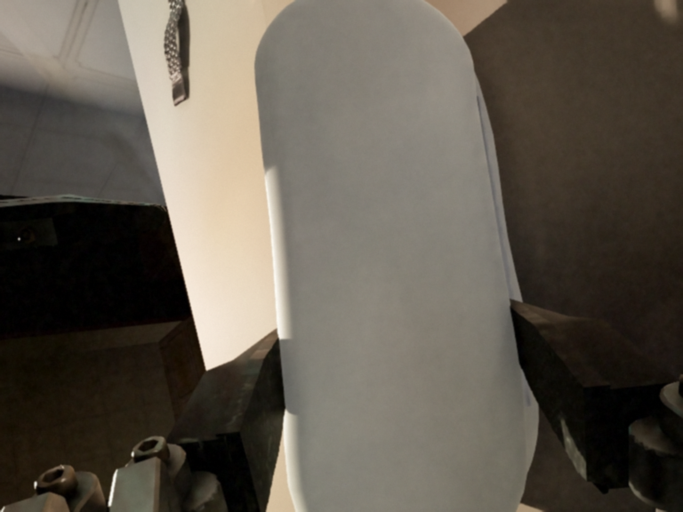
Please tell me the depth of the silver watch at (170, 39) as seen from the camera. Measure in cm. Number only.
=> 33.3
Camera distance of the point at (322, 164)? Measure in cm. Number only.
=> 12.4
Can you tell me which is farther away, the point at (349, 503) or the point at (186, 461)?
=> point at (349, 503)
